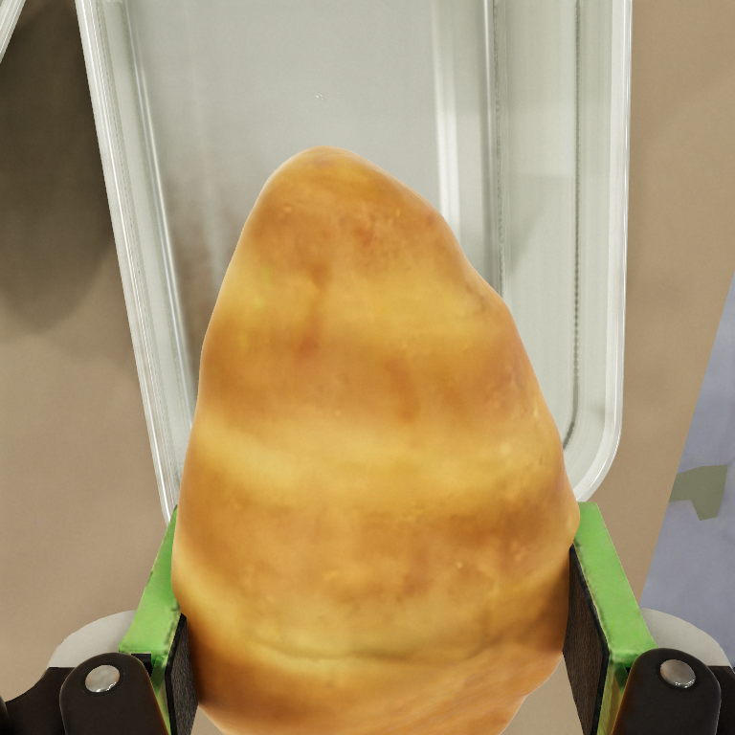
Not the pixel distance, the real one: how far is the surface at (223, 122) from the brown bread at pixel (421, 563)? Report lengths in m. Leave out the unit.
0.157
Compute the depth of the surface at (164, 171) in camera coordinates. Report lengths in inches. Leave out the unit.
8.7
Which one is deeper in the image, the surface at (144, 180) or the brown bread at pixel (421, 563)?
surface at (144, 180)
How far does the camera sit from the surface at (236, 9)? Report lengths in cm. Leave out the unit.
21.6
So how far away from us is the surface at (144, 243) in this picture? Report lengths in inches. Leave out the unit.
7.8
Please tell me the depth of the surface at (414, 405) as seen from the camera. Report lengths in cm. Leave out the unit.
10.4
